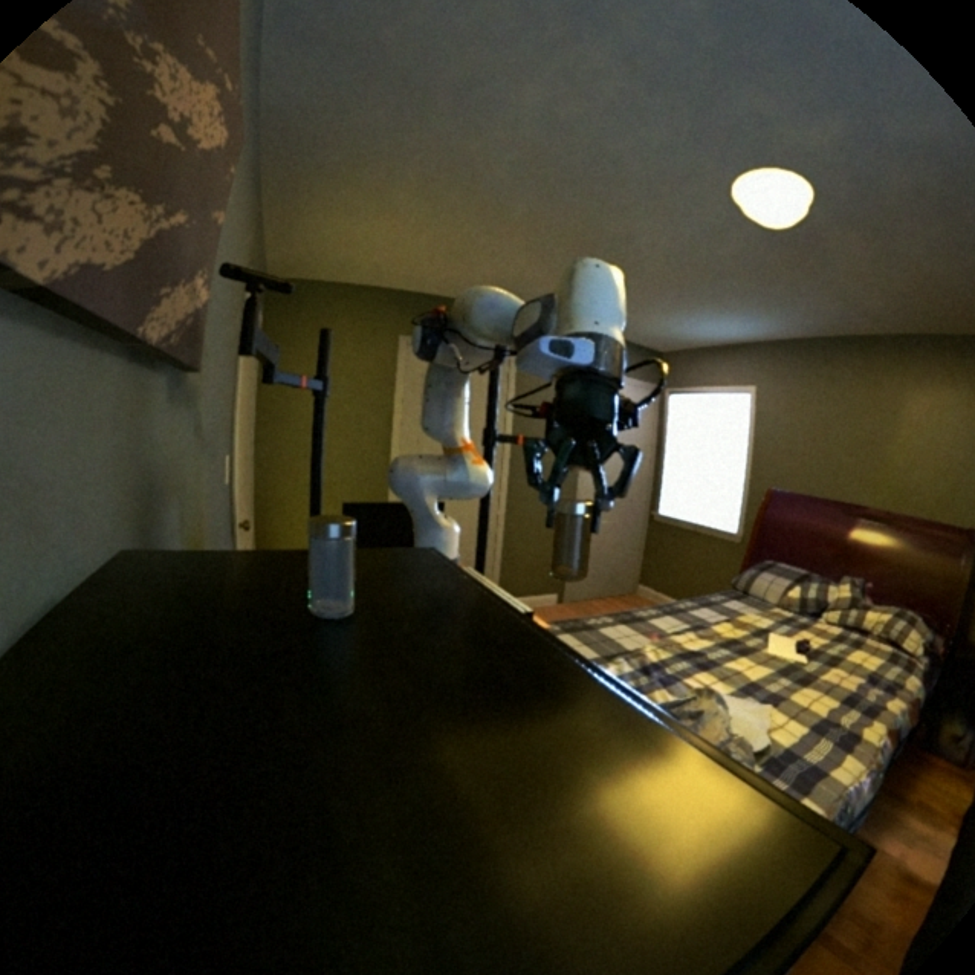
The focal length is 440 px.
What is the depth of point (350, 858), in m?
0.142
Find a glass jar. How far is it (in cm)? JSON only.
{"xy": [338, 586], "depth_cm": 38.2}
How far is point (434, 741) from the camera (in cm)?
23.1
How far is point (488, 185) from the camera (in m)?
1.454
